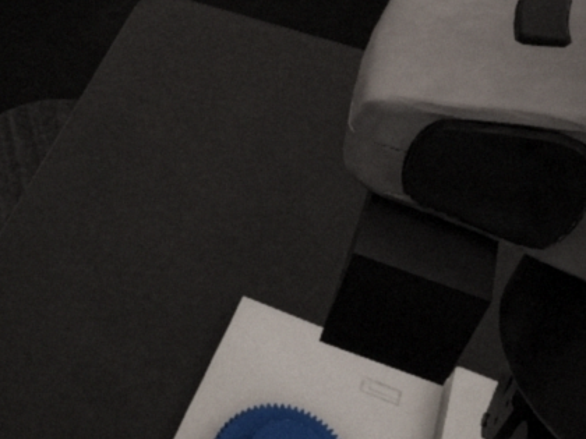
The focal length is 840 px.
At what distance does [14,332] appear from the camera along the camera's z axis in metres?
0.40

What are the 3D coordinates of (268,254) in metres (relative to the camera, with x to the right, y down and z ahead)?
(-0.014, 0.019, 0.473)

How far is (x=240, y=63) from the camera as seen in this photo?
0.60 m

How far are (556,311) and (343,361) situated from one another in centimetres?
25.3

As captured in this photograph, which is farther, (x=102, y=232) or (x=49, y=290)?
(x=102, y=232)

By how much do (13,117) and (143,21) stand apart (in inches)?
43.11

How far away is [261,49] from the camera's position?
61.6 centimetres

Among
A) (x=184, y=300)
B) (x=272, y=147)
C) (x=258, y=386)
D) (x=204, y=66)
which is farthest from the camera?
(x=204, y=66)

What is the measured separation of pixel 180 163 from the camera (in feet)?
1.67

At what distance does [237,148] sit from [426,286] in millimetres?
394

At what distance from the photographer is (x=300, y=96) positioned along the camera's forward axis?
0.59 metres

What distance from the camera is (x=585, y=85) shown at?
138 mm

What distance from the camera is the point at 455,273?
0.15m

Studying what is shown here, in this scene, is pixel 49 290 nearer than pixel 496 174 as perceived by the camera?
No

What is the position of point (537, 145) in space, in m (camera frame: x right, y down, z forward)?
(0.040, -0.012, 0.135)

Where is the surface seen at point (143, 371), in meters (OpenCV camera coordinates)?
(-0.071, 0.072, 0.400)

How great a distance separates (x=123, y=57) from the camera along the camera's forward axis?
0.57 metres

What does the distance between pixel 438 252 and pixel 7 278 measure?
0.32 m

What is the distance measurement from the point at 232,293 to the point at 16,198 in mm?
1119

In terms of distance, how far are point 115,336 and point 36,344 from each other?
0.118 ft

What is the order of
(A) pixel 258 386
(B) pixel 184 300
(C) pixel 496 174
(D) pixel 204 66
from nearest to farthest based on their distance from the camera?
(C) pixel 496 174 → (A) pixel 258 386 → (B) pixel 184 300 → (D) pixel 204 66

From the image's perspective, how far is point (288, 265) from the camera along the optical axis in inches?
18.50

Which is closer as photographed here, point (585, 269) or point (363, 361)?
point (585, 269)
